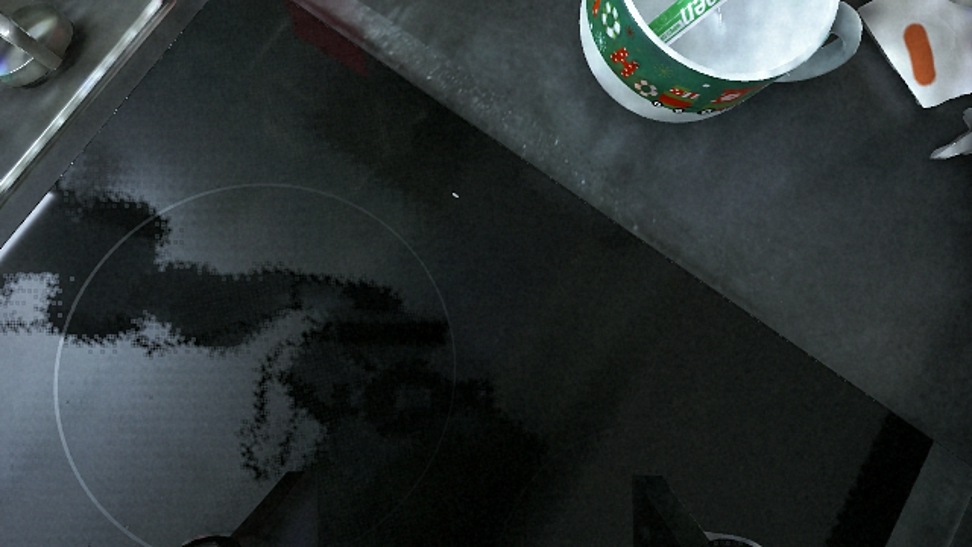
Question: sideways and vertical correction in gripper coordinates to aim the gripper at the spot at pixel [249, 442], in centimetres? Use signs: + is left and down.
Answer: 12.2, 3.7

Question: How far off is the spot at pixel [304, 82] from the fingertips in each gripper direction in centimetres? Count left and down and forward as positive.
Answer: 10.1, -16.0, 17.7

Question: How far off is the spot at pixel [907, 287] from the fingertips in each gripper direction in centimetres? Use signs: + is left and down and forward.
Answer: -28.0, -3.9, 21.7

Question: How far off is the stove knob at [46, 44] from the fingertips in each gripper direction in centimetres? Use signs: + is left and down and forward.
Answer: 23.2, -17.5, 15.5

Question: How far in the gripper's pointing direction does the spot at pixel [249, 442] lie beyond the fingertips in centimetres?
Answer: 13.9

